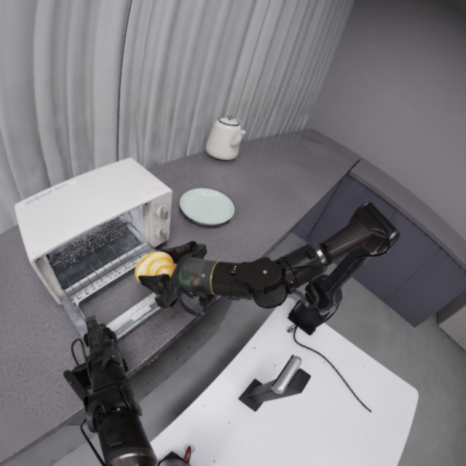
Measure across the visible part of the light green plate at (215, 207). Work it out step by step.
Actual size: about 19.3 cm
Opposite edges: (180, 207), (234, 207)
Size in the image = 234 - 180 = 54 px
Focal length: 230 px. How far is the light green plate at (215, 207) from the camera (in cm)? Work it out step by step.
Depth = focal length * actual size / size in the image = 230 * 19.3 / 54 = 82.2 cm
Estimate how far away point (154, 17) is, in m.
0.501
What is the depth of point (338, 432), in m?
0.433
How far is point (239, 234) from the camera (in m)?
0.774
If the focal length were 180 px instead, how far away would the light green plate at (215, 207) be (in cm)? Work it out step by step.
Depth = focal length * actual size / size in the image = 180 * 19.3 / 54 = 64.3 cm
